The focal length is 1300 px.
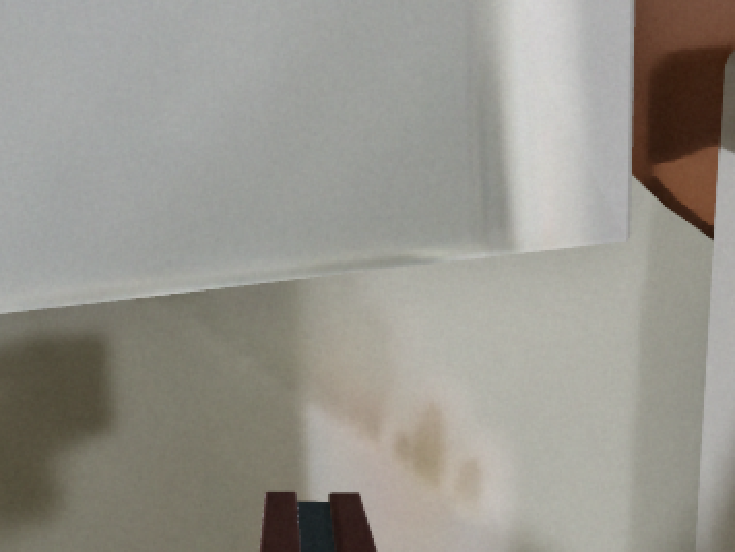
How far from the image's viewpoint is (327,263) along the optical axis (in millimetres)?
205

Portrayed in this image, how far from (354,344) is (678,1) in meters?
0.09

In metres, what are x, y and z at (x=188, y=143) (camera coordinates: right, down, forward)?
(-0.026, -0.019, 0.189)

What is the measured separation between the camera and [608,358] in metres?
0.28

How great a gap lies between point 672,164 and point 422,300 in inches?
2.23

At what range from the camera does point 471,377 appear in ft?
0.90

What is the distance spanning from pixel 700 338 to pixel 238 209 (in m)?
0.12

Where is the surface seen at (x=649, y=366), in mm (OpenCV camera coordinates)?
(58, 19, 278)

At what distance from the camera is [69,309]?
256 millimetres

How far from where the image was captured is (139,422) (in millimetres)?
265

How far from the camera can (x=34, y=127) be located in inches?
6.97

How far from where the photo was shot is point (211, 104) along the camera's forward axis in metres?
0.19

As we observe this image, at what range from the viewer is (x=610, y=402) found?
27.9 cm

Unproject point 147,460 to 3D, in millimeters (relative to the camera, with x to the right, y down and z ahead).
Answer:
(-45, 38, 268)

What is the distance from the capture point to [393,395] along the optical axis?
0.890 feet

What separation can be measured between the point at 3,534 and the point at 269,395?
0.06 metres
